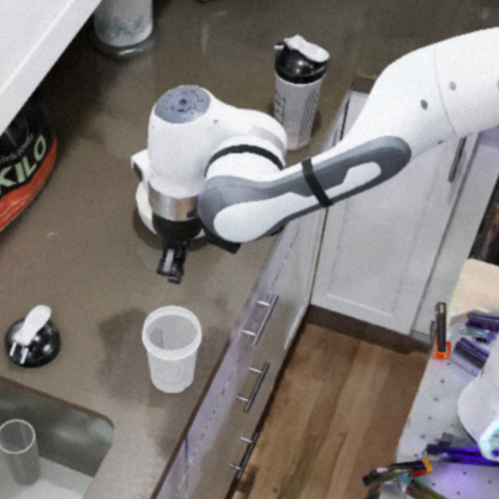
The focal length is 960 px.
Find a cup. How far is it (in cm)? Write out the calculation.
Location: (174, 340)
Edges: (171, 306), (171, 392)
Span in pixels = 392 - 306 = 86 px
Actual span ~ 14.6 cm
Depth = focal length * actual span / span in pixels = 960 * 14.6 / 86 = 163.0 cm
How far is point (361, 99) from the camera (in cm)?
204.1
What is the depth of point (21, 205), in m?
1.780
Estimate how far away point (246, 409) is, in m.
1.951
